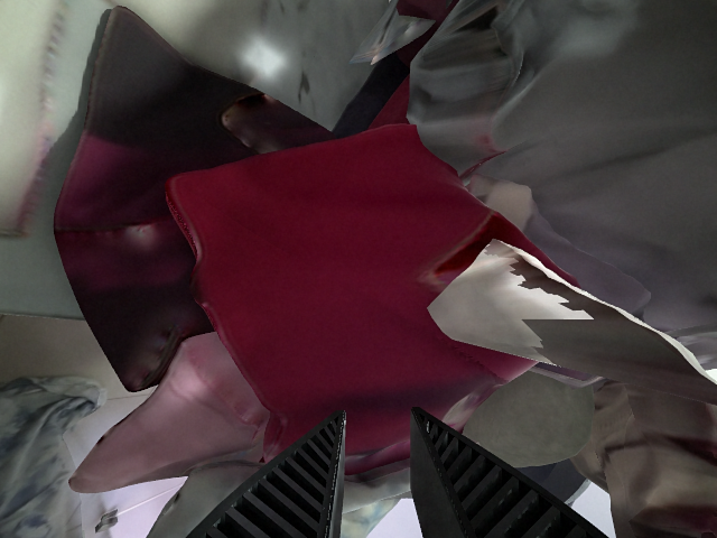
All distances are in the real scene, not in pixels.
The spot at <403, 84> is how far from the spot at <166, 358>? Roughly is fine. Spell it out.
twenty-three centimetres
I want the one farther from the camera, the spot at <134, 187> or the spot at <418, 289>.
the spot at <134, 187>
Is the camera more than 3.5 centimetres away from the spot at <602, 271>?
yes
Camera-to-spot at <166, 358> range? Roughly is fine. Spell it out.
thirteen centimetres
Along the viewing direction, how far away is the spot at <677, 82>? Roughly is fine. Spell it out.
seven centimetres
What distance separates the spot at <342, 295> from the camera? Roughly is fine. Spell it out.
nine centimetres
